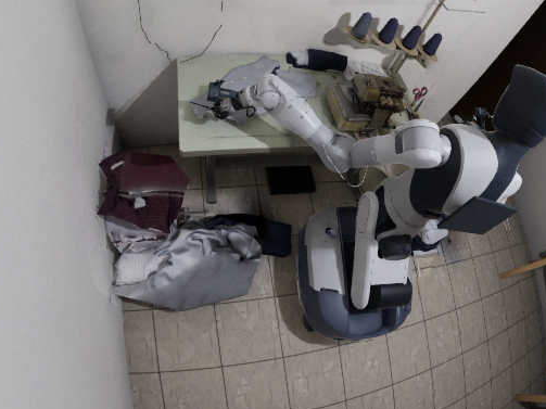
Seen from the camera, the overlock machine at x=367, y=94 lies at a depth of 1.10m.
From where the picture was taken, the surface at x=36, y=202 is about 0.64m away.
The straight-line distance between the surface at x=433, y=230 and the overlock machine at x=367, y=94 is 1.24m.
The estimated distance from the maroon fabric at x=152, y=188 to the surface at x=192, y=332 is 0.78m.
The camera is separated from the maroon fabric at x=152, y=188 by 1.28m.
The extra depth of the surface at x=433, y=230 over the surface at x=177, y=246 is 0.53m.
